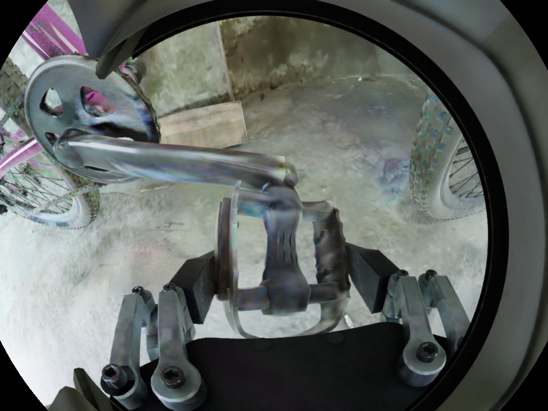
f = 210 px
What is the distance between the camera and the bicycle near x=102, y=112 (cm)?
Approx. 11.7 cm.
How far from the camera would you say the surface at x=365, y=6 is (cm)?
Approx. 1.0 cm.
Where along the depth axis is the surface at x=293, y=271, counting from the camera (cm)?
Approx. 10.5 cm.
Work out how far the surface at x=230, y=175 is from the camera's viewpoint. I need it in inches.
Approx. 5.1 in.
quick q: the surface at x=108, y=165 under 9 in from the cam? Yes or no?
Yes.
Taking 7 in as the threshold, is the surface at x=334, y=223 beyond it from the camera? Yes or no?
No.
